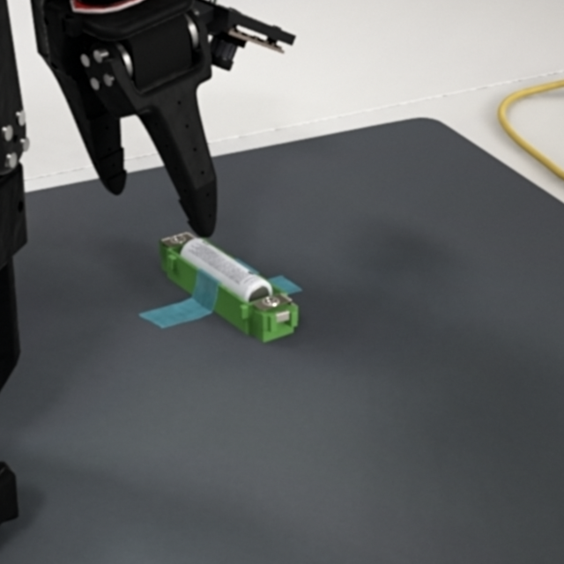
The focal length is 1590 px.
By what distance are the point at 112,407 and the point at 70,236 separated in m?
0.151

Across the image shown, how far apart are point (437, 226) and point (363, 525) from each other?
23.7 centimetres

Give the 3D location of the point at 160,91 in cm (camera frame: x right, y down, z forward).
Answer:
(-4.7, -7.5, 61.9)

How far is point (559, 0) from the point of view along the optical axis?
105.4 cm

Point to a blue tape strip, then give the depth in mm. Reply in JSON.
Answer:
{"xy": [201, 293], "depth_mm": 667}

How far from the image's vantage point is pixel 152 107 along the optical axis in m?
0.617

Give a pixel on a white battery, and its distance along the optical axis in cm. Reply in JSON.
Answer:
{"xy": [233, 274], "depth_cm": 65.6}

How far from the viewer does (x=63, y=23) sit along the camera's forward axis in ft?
1.999

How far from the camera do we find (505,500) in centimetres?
54.6

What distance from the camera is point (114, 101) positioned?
61.7cm

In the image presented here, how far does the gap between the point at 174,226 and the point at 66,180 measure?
0.082 metres

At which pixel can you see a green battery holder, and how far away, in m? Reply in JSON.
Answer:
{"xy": [270, 317], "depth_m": 0.635}

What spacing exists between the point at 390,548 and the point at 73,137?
0.387m

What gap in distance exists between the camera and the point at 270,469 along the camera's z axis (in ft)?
1.843

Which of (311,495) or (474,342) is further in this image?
(474,342)

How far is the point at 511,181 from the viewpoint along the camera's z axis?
30.94 inches

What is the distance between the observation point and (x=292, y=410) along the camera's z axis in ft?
1.957

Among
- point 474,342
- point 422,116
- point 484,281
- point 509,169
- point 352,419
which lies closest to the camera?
point 352,419

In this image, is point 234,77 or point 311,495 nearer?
point 311,495

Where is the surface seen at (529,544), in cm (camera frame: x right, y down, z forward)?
(8.0, 8.5, 52.5)
